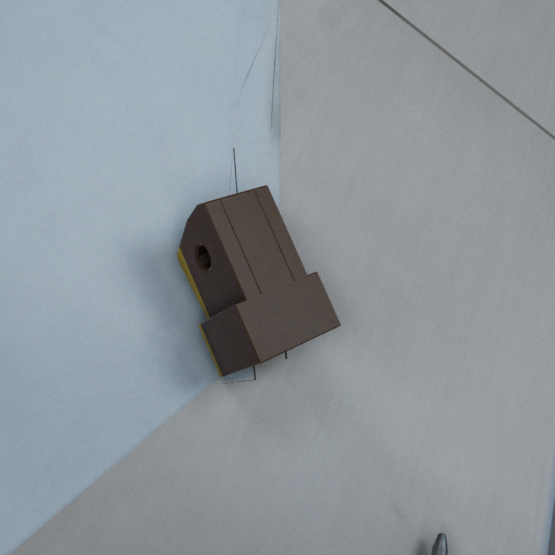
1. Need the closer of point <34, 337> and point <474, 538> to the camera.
Point <34, 337> is in front.
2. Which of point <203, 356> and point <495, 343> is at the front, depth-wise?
Point <203, 356> is closer.
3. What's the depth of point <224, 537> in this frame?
Around 18.7 centimeters.
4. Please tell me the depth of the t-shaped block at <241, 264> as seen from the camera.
Its depth is about 18.6 centimeters.
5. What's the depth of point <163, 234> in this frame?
Looks like 21.2 centimeters.
